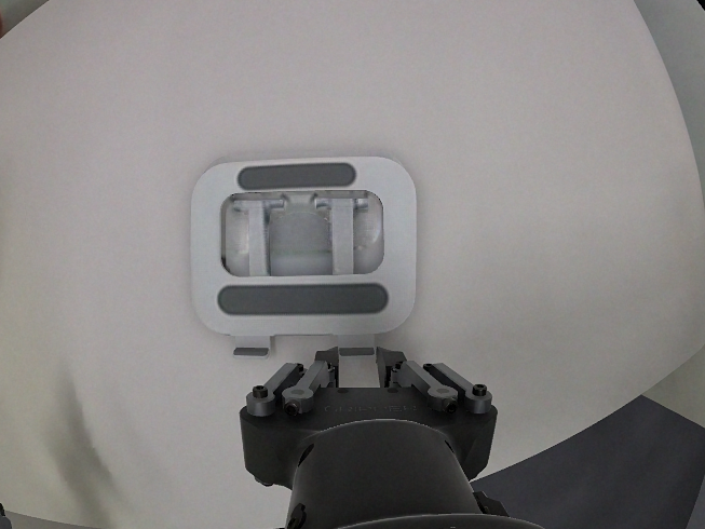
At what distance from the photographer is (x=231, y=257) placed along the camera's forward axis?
237 mm

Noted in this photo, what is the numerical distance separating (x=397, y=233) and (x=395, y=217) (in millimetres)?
11

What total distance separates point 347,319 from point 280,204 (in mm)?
87

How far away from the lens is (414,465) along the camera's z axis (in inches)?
2.62

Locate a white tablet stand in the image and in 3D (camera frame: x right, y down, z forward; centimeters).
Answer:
(284, 226), at (-4.6, -2.6, 23.5)

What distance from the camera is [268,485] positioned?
0.113m

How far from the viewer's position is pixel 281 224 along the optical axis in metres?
0.235

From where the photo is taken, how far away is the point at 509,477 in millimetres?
1062

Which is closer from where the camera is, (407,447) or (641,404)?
(407,447)

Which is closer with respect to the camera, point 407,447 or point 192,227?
point 407,447

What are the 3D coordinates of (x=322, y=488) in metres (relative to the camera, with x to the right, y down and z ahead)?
(-0.006, 0.047, 0.064)

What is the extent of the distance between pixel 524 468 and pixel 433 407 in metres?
1.335

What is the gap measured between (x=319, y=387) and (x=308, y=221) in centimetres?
12.4

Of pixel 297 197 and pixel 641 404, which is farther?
pixel 641 404

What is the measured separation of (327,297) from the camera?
0.229 m

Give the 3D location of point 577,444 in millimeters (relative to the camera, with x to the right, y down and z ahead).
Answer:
(887, 707, 1069)

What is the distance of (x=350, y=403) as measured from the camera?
0.405ft

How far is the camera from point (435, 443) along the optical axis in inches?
3.20
